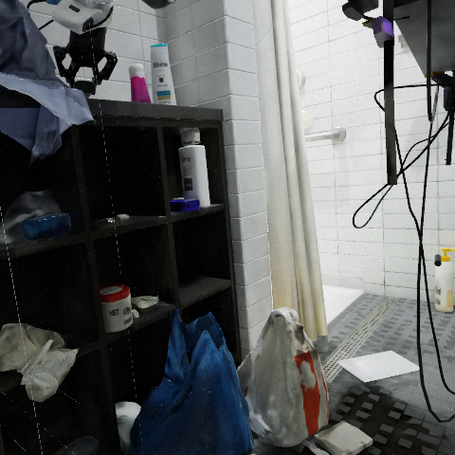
**Question:** From the camera, how far is the blue grey cloth at (1, 53)?
Options: 47.3 in | 26.6 in
**Answer:** 26.6 in

**Question:** Could a parallel gripper set to 4 in close around the blue rounded block at (61, 221)?
Options: Yes | No
**Answer:** Yes

**Question:** Give me the longest visible dimension of the blue rounded block at (61, 221).
Options: 2.2 in | 6.8 in | 3.9 in
**Answer:** 3.9 in

**Question:** Is it the white paper sheet at (367, 367) or the blue rounded block at (61, 221) that's closer to the camera?
Options: the blue rounded block | the white paper sheet
**Answer:** the blue rounded block

